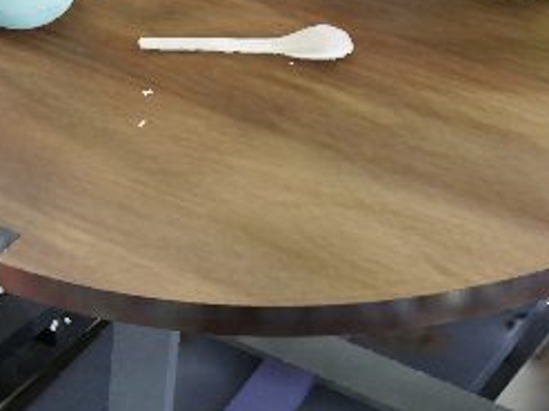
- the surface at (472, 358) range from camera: 1434 millimetres.
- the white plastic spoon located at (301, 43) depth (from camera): 1063 millimetres.
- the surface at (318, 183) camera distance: 951 millimetres.
